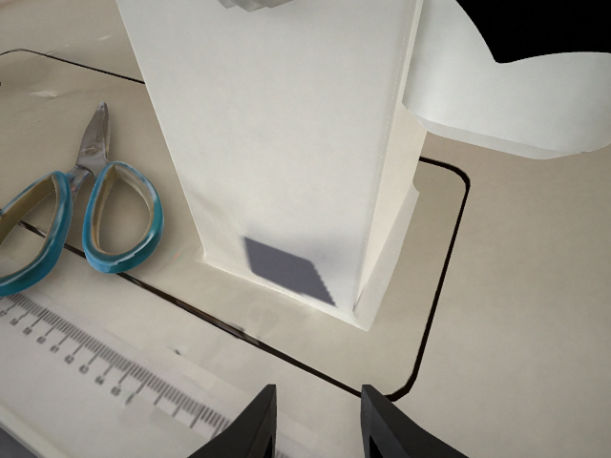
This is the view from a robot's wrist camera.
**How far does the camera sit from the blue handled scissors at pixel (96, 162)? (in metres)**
Around 0.246m.

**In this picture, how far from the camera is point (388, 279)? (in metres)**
The depth is 0.189m.

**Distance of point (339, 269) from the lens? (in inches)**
Approximately 5.7in.

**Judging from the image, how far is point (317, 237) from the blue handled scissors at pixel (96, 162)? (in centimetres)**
Close to 19.6cm.

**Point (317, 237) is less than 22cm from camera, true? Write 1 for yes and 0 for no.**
1

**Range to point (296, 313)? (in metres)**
The camera is 0.176m from point (296, 313).

